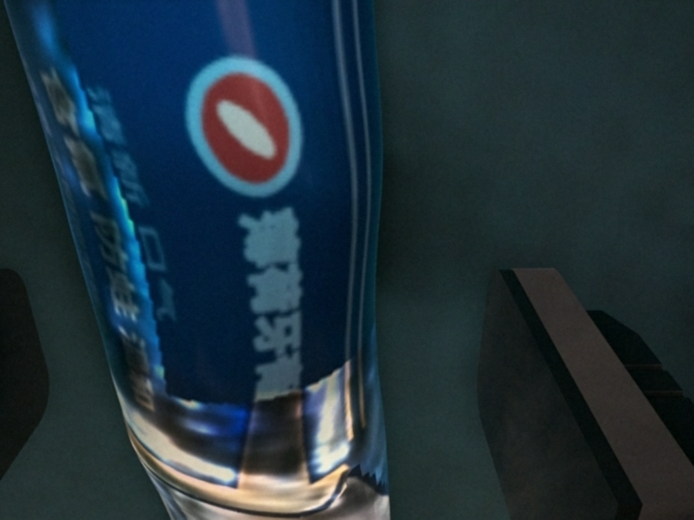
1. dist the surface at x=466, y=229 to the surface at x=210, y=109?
5.6 centimeters.
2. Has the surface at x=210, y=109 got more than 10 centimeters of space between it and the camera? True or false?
False.
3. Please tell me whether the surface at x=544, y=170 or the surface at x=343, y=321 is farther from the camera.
The surface at x=544, y=170.
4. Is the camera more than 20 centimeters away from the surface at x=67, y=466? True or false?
False.
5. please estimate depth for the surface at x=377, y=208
7.1 centimeters.
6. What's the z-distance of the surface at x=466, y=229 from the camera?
9.8 centimeters.
